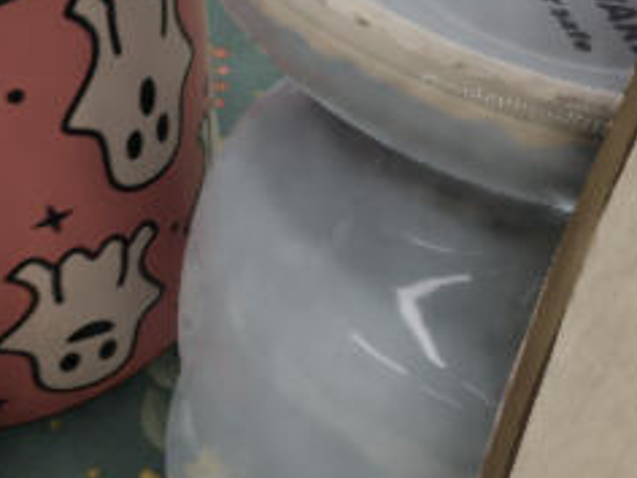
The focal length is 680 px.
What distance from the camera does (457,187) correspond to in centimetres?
5.9

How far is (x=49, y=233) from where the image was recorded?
9.6 centimetres

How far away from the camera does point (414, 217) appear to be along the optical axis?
0.062 metres

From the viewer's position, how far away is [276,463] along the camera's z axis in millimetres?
72

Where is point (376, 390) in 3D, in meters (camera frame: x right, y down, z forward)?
(0.006, 0.014, 0.062)

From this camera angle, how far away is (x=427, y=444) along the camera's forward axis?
6.1 centimetres

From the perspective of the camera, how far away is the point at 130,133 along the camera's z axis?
0.319 feet

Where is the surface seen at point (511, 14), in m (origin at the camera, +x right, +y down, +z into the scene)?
(0.016, -0.018, 0.055)

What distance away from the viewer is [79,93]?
87 mm

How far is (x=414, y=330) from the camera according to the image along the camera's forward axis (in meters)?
0.061

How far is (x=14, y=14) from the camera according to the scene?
0.248ft
